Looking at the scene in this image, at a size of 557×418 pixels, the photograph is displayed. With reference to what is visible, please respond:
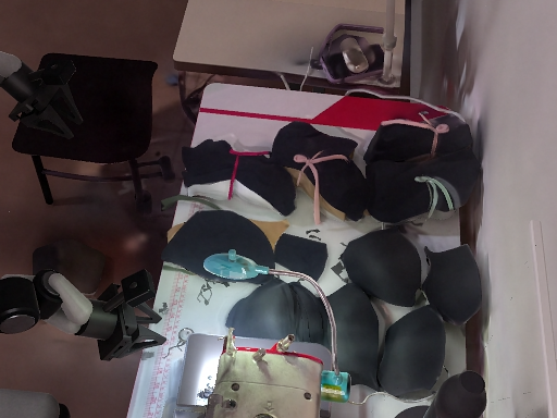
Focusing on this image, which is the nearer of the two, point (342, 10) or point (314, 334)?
point (314, 334)

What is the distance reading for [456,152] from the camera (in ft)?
4.961

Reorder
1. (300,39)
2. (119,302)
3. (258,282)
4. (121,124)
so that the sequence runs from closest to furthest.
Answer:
(119,302)
(258,282)
(300,39)
(121,124)

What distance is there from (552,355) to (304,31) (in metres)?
1.293

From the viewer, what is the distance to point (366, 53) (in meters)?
1.776

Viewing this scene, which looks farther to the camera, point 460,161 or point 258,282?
point 460,161

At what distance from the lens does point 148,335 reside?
3.923ft

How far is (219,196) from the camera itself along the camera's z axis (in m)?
1.482

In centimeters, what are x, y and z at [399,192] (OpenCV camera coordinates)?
(21.8, -3.0, 143.1)

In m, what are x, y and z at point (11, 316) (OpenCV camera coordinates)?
(-0.358, 0.144, 1.065)

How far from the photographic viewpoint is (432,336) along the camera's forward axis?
1.272m

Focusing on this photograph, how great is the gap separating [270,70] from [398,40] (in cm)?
31.3

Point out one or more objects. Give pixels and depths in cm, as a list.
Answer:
- black cup (460,304): 131.1 cm

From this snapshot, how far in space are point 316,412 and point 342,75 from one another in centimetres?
92.0

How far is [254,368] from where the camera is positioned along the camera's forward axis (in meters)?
1.017

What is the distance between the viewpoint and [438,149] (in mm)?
1506

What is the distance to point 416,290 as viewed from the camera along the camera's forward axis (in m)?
1.351

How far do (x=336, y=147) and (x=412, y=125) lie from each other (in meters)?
0.149
